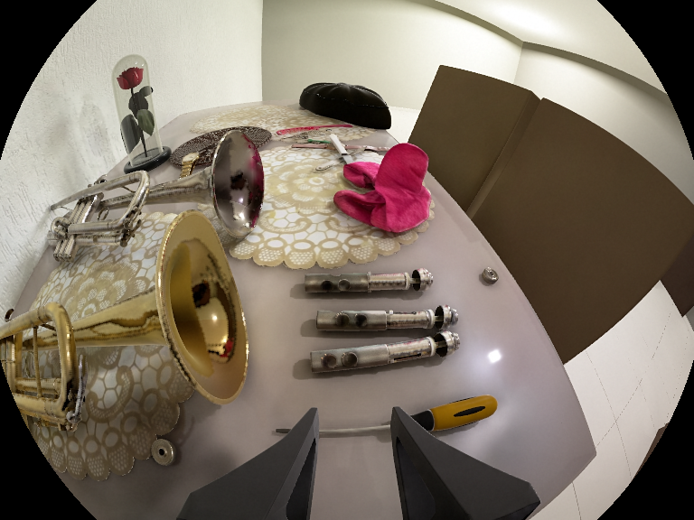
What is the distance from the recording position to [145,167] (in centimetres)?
38.9

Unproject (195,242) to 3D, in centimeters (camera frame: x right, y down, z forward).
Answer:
(-10.0, -1.2, 14.4)

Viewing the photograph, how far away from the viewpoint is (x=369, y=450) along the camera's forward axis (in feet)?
0.45

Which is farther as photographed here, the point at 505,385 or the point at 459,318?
the point at 459,318

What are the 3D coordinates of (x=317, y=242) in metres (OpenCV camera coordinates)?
(-0.033, -0.020, 0.276)

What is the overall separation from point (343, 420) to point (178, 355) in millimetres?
124

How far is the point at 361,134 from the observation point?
1.873 ft

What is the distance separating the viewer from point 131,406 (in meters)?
0.12

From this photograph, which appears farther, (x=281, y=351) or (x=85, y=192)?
(x=85, y=192)

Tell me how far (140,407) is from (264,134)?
0.57m

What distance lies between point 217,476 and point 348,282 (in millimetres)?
198

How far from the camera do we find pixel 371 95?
0.59m

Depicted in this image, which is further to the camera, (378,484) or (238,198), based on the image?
(238,198)

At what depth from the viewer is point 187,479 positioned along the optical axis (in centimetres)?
10.0

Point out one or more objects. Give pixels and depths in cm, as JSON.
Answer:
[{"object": "silver trumpet", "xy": [239, 194], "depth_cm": 28.1}, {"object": "gold trumpet", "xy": [195, 294], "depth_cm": 16.4}, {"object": "pink cloth", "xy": [410, 201], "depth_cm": 29.9}, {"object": "silver valve piston", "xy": [328, 320], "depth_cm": 19.3}, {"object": "small valve cap", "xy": [164, 459], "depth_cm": 10.1}]

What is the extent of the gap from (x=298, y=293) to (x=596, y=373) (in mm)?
1806

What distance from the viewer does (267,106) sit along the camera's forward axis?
2.616 feet

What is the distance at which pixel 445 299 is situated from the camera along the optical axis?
0.778 ft
